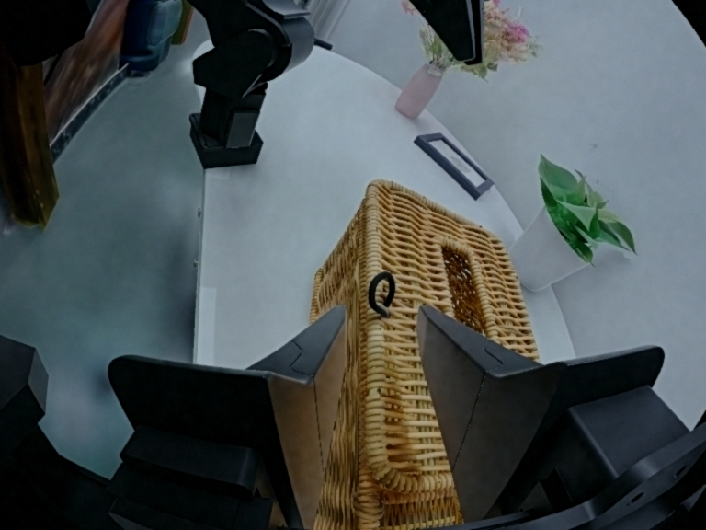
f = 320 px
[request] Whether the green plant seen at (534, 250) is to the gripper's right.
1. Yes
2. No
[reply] 1
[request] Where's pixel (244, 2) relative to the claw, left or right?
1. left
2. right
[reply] 1
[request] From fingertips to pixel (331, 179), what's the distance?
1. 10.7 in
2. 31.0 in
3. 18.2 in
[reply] 1
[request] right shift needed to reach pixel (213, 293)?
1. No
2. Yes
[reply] 1
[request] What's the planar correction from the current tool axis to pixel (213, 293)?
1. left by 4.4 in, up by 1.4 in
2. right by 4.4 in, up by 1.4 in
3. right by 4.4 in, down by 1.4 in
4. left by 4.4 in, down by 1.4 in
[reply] 4
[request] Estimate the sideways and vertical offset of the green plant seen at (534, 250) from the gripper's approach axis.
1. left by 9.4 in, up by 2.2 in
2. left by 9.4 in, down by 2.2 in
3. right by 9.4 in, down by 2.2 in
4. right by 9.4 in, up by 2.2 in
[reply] 3
